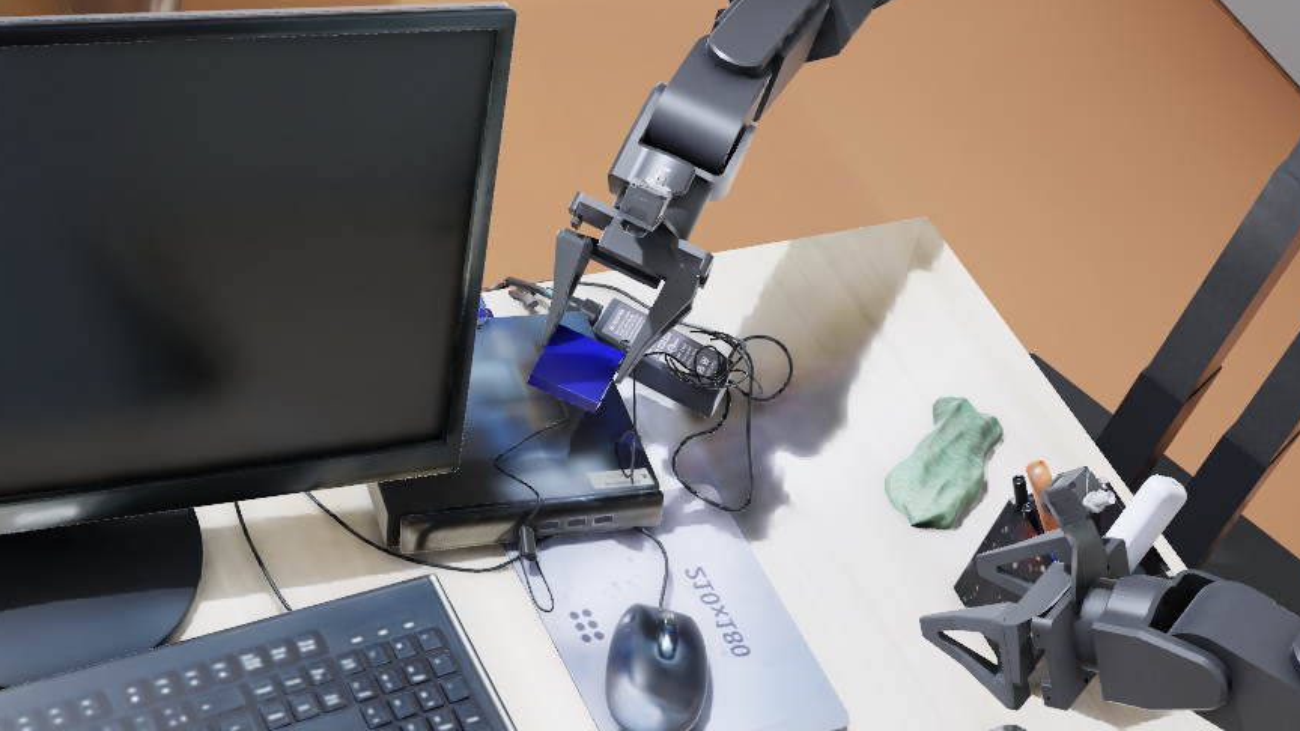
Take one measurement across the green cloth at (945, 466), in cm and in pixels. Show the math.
Physical size ≈ 6.0 cm
Endpoints: (914, 445), (980, 489)
Size in the image = √((980 − 914)² + (489 − 445)²) = 79 px
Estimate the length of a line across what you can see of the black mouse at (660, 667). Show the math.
Physical size ≈ 6.8 cm
Endpoints: (605, 667), (707, 667)
Size in the image = 707 − 605 = 102 px
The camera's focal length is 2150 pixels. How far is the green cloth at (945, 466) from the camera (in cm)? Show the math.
Distance = focal length × physical size ÷ size in the image = 2150 × 6.0 ÷ 79 = 163.3 cm
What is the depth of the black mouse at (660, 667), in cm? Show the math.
Distance = focal length × physical size ÷ size in the image = 2150 × 6.8 ÷ 102 = 143.3 cm
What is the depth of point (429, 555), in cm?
145.3
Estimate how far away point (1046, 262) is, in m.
3.070
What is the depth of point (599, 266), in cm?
279.7
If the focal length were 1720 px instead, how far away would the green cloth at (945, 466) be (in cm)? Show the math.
Distance = focal length × physical size ÷ size in the image = 1720 × 6.0 ÷ 79 = 130.6 cm
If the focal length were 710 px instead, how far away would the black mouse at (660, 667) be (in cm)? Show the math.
Distance = focal length × physical size ÷ size in the image = 710 × 6.8 ÷ 102 = 47.3 cm
